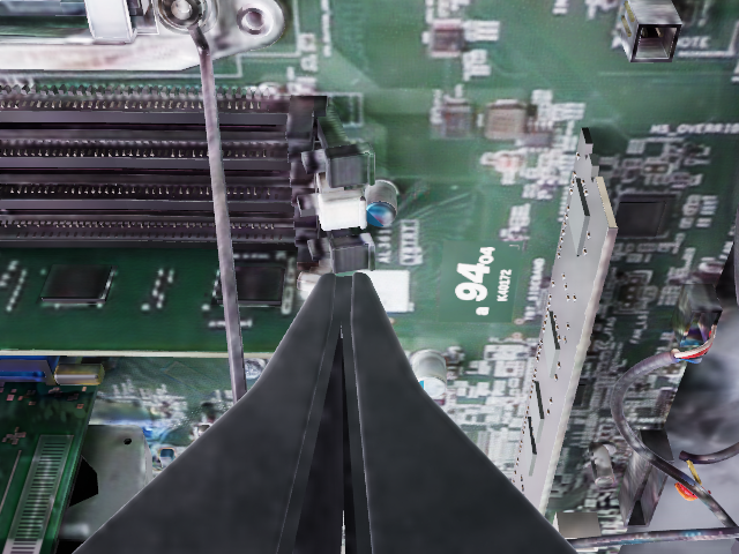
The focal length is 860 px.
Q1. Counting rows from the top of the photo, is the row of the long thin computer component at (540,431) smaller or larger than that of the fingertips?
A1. larger

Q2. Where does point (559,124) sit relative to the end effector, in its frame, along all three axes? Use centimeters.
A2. right 3.8 cm, up 1.1 cm, forward 6.2 cm

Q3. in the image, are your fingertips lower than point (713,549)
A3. no

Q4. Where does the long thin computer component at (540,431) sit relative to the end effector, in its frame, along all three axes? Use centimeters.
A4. right 4.2 cm, down 6.3 cm, forward 7.3 cm

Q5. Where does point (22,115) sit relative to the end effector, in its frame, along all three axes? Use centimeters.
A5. left 5.9 cm, up 1.3 cm, forward 5.7 cm

